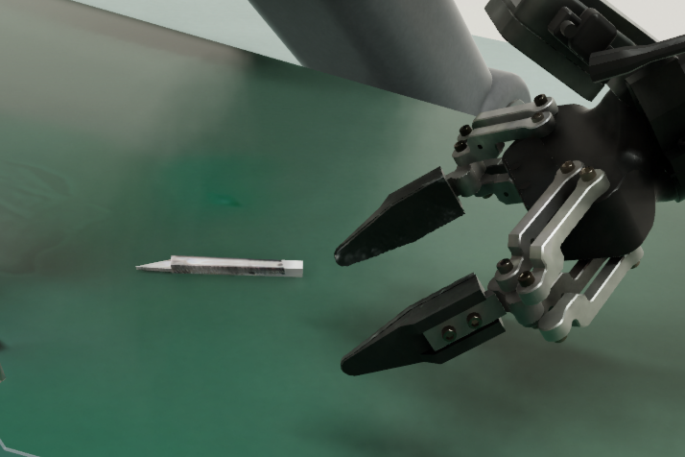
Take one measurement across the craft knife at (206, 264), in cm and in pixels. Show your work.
Actual span ≈ 7.9 cm
Edge pixels: (150, 263), (302, 268)
Span in pixels = √((302 − 150)² + (268 − 263)²) = 152 px
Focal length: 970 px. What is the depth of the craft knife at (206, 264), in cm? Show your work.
Distance = focal length × actual span / span in pixels = 970 × 7.9 / 152 = 50.4 cm
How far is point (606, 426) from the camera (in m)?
0.404
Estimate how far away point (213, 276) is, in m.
0.500
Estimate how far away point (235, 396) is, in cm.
41.2
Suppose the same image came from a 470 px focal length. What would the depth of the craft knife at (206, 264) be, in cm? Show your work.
Distance = focal length × actual span / span in pixels = 470 × 7.9 / 152 = 24.4 cm
